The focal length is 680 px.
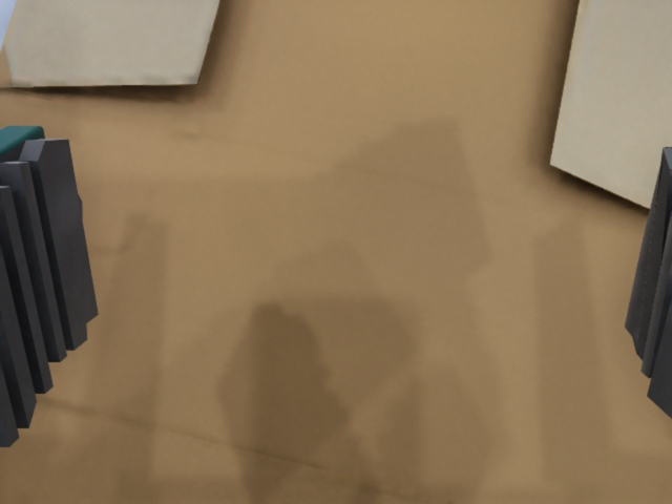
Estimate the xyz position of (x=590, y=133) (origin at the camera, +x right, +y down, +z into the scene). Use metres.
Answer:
(0.044, -0.020, 0.117)

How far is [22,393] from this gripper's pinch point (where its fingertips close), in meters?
0.04

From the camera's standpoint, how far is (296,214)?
122 millimetres

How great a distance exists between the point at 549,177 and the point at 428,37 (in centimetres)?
3.4

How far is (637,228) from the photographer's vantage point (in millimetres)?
120

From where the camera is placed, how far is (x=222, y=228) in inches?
4.81

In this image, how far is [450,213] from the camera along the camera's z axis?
12.1 cm

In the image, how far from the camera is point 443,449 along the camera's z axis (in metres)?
0.12

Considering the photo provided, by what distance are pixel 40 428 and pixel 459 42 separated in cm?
10.1

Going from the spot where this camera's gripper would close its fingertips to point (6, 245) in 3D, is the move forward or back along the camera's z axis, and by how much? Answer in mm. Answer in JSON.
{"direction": "back", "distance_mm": 17}

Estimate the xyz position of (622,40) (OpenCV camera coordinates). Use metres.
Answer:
(0.050, -0.037, 0.120)

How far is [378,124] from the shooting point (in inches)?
4.90

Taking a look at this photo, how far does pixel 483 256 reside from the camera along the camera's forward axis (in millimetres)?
120

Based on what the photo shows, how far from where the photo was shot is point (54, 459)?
117 mm

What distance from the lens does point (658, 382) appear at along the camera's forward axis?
7.0 cm

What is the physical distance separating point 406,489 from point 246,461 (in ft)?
0.09

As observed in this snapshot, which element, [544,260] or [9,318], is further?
[544,260]

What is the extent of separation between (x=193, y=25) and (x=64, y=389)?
0.07 metres

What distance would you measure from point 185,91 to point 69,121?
2.2cm

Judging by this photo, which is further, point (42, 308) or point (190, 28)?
point (190, 28)

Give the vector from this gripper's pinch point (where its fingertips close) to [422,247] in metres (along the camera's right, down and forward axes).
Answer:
(0.013, 0.001, 0.040)

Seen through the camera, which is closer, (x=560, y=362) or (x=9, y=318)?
(x=9, y=318)

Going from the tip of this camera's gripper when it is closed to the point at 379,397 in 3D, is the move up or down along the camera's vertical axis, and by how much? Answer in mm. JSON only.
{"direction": "down", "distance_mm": 27}

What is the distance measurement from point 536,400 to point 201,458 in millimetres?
58

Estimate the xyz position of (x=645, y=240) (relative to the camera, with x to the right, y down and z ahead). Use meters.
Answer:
(0.035, -0.001, 0.078)
